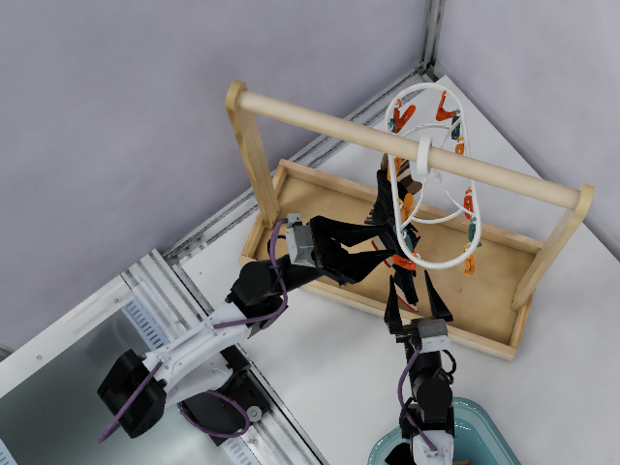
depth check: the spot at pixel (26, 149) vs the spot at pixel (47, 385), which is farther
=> The spot at pixel (47, 385).
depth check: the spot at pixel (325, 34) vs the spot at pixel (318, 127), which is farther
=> The spot at pixel (325, 34).
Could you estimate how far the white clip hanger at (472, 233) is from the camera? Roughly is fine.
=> 135cm.
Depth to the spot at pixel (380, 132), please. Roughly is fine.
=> 126cm.
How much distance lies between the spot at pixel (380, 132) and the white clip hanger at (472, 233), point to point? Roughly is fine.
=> 23cm.
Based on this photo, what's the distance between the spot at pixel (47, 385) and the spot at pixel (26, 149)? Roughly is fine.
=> 66cm.
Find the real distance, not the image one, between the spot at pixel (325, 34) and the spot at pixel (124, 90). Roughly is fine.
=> 44cm.
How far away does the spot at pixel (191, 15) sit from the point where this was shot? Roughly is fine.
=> 127cm.
